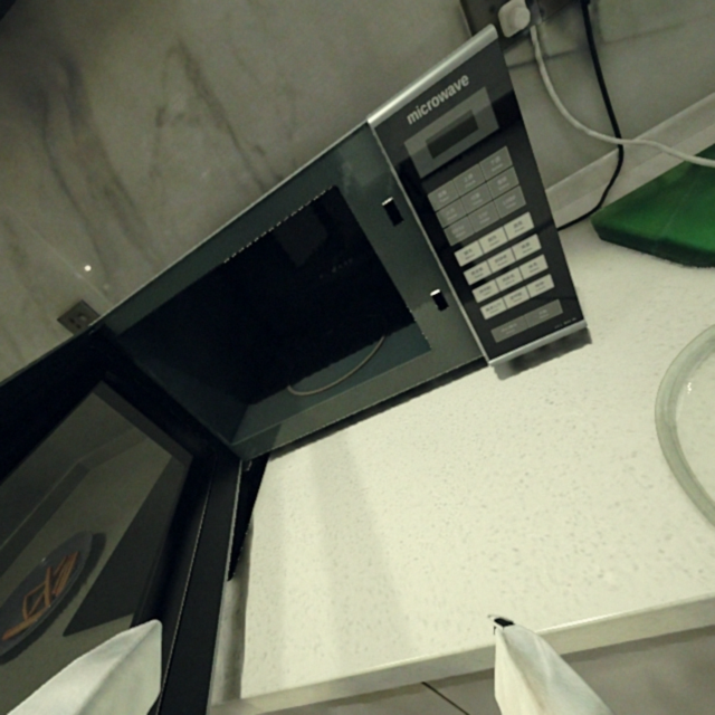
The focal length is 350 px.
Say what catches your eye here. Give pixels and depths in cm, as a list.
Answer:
- white plug (512,16): 47.8 cm
- white power cable (549,85): 52.8 cm

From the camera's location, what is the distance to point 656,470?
0.24 meters

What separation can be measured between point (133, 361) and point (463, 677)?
47.5cm

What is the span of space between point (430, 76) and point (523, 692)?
0.31m

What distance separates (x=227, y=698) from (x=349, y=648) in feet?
0.39

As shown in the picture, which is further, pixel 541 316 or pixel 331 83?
pixel 331 83

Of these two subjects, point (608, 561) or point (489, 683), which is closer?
point (608, 561)

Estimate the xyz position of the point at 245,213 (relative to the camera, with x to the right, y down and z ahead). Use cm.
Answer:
(-10.6, -13.6, 32.9)

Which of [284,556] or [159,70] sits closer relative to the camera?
[284,556]

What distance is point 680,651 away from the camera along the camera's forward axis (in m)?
0.27

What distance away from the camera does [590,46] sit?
0.51 meters

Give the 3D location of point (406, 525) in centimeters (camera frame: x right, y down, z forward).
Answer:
(4.4, 15.3, 31.8)

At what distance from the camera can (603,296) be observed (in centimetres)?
40.2

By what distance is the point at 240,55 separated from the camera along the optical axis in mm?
536

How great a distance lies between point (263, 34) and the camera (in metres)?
0.52

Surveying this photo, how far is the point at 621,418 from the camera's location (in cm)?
28.5

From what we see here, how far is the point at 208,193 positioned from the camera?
638 mm

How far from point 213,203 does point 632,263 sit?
2.170 ft
